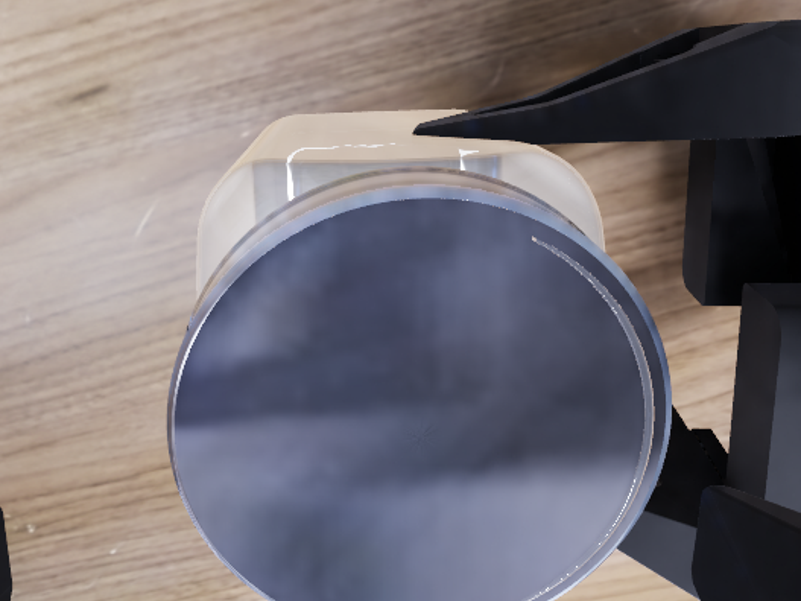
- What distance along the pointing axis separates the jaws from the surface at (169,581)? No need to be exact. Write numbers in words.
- sixteen centimetres
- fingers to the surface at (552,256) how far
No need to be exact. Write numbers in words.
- five centimetres
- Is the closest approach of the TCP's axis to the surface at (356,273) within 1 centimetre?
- no
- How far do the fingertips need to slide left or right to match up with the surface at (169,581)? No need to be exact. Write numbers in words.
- seven centimetres left
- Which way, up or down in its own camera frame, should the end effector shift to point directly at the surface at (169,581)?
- down
